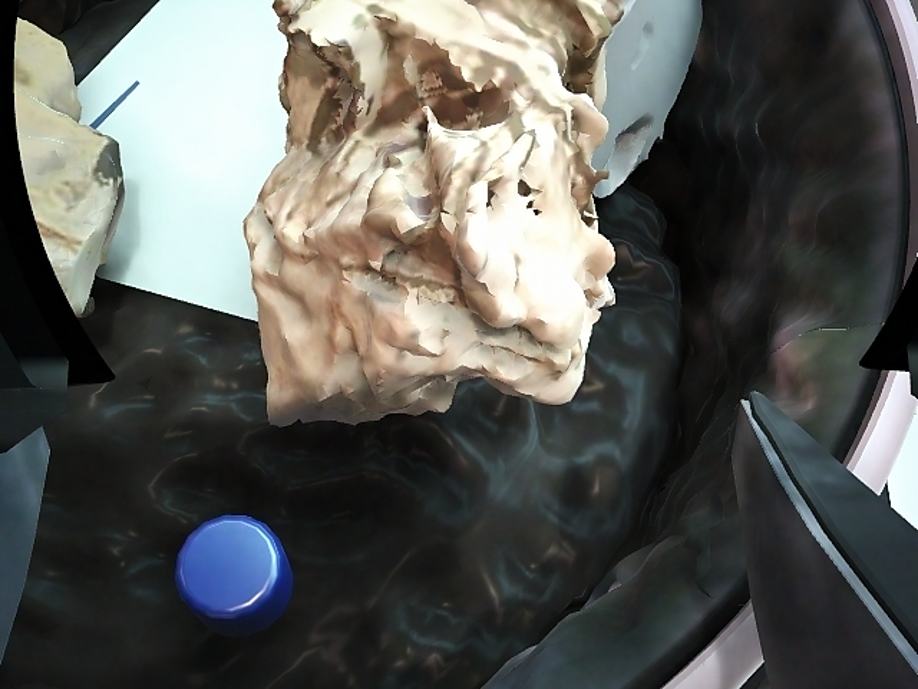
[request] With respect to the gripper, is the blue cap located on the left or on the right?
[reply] Left
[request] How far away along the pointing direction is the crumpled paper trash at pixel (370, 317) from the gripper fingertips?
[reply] 2.3 cm
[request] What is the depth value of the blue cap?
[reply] 16.6 cm
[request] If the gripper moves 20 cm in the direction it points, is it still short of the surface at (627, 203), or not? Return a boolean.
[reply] False
